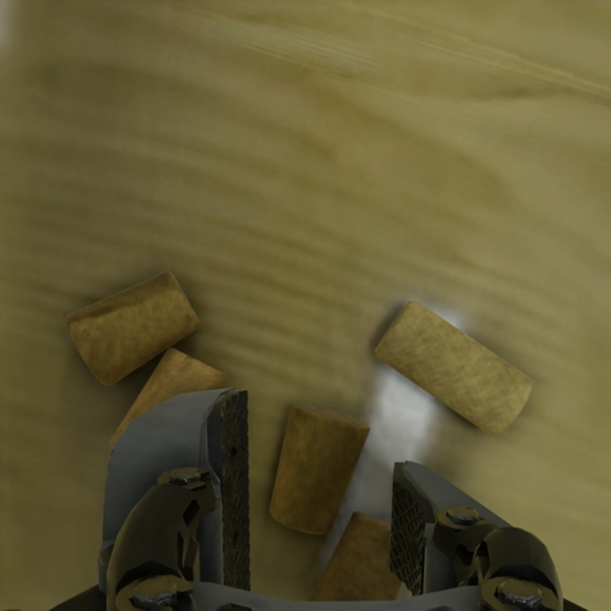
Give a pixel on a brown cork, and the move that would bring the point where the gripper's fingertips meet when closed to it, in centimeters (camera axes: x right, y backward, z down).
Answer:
[317,459], offset (0.0, -1.1, -0.4)

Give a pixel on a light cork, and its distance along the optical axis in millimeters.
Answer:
(473, 376), 184 millimeters

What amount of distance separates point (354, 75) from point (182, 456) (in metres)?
0.134

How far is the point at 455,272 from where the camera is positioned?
206 mm

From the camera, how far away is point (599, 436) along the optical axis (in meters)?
0.202

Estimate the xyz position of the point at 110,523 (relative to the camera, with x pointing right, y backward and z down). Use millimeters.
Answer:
(-34, -121, 38)

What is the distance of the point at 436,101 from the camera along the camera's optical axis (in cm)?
21.0

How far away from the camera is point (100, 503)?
20.1cm

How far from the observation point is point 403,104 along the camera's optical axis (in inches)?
8.26

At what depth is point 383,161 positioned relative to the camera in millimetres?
208

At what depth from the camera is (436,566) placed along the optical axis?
0.115 m

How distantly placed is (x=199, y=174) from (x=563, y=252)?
11.0 cm

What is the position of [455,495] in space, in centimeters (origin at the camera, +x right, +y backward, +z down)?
(3.0, -14.2, 3.8)

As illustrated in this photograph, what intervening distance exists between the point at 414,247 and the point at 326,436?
0.063 metres

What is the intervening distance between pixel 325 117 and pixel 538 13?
7.2 centimetres

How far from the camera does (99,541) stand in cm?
20.0
